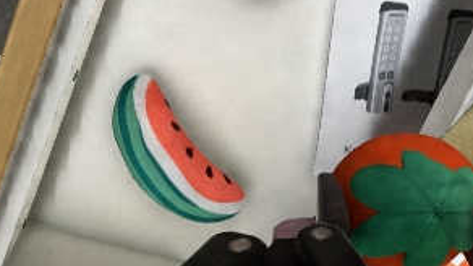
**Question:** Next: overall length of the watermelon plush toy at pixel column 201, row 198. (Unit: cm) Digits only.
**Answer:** 12.0

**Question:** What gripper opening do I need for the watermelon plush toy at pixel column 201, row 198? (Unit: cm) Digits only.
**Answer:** 5.0

